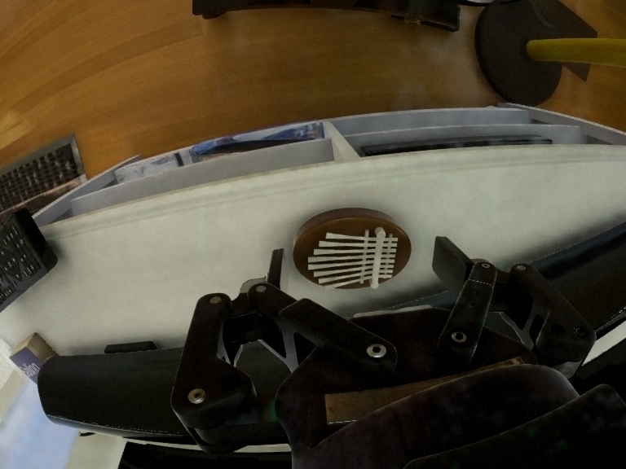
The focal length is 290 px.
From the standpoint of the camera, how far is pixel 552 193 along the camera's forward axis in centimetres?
16.9

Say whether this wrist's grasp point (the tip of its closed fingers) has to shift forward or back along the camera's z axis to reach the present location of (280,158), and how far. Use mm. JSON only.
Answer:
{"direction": "forward", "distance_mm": 271}

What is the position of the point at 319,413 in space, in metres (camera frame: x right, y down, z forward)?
(0.002, 0.044, 0.064)

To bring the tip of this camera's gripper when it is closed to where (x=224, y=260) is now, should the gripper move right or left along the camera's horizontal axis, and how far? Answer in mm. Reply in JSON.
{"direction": "left", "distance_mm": 85}

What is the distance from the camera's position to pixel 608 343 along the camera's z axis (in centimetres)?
29.8

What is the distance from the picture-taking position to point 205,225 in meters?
0.173

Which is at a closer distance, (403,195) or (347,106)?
(403,195)

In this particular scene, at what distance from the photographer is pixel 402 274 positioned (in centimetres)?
19.6

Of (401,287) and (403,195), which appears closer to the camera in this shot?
(403,195)

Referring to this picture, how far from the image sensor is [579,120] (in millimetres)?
409

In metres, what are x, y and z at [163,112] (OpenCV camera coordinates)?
(-0.420, -0.342, 0.704)

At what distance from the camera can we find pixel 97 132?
70.8cm

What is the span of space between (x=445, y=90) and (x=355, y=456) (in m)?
0.872

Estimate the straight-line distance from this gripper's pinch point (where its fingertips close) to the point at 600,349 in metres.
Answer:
0.516

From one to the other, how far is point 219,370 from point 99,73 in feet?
3.177

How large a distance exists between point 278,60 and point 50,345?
0.753 meters

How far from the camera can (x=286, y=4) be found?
19.76 inches

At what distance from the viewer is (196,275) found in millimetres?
190

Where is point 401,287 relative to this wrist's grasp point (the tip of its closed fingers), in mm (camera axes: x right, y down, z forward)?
(36, 29, 26)

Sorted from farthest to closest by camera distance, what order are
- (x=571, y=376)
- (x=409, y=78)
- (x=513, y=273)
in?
(x=409, y=78) → (x=513, y=273) → (x=571, y=376)

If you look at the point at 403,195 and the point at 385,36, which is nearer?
the point at 403,195

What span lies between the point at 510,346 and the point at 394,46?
79.1 cm

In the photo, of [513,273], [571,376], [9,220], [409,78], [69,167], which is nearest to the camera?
[571,376]

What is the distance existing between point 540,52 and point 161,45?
1.016 meters

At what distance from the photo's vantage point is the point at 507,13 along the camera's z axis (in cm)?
52.6

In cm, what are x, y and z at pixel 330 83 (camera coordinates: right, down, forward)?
(4.5, -39.1, 69.3)

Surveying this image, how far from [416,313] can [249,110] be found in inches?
29.36
